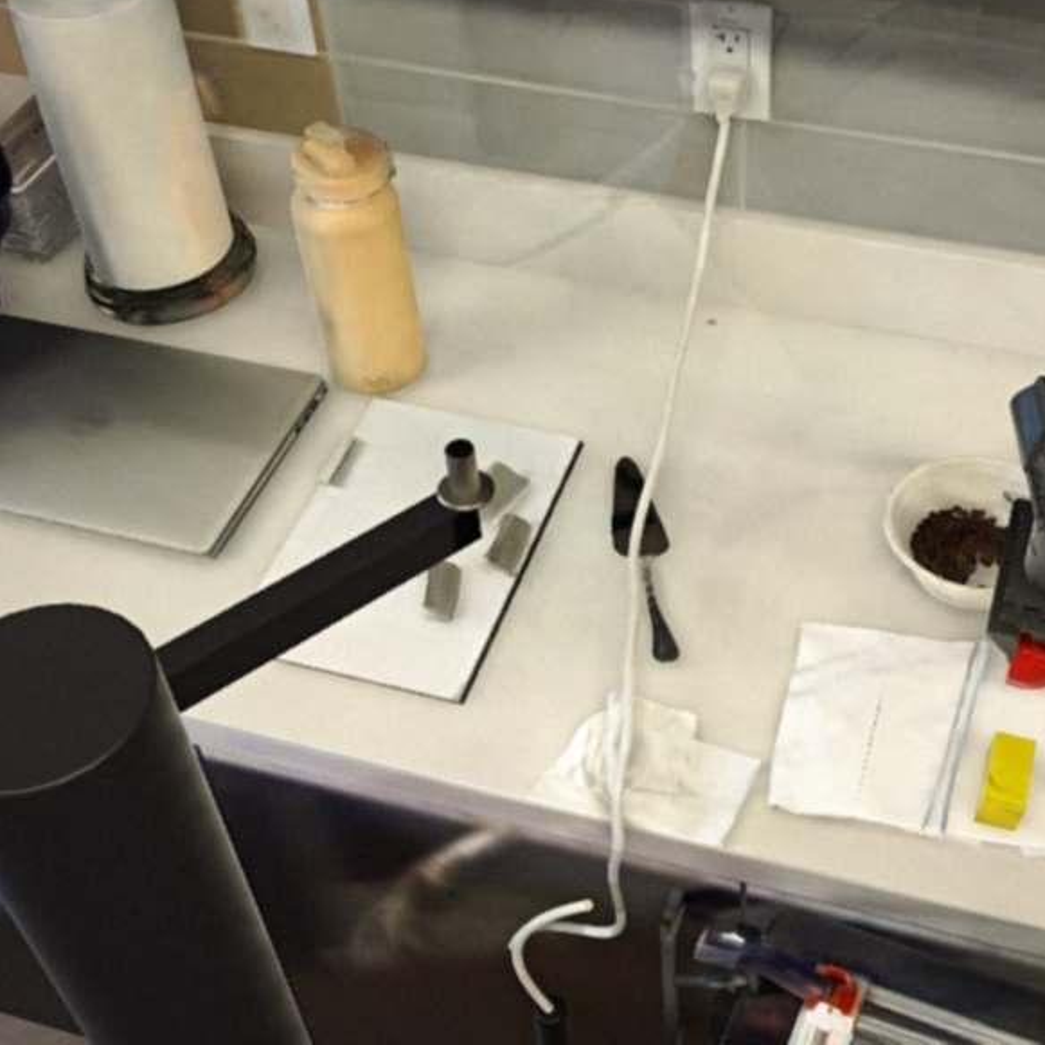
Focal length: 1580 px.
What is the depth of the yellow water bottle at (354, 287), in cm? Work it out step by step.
Physical size ≈ 9.1 cm
Edges: (311, 296), (413, 277)
Apparent size = √((413 − 311)² + (296 − 277)²) = 104 px
Distance from the camera = focal length × physical size / apparent size = 1580 × 9.1 / 104 = 138.2 cm
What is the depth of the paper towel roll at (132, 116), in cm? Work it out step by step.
Physical size ≈ 13.3 cm
Edges: (50, 141), (197, 97)
Apparent size = √((197 − 50)² + (141 − 97)²) = 153 px
Distance from the camera = focal length × physical size / apparent size = 1580 × 13.3 / 153 = 137.3 cm
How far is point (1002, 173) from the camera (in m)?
1.380
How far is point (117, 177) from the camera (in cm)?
141.1
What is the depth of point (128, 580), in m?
1.304
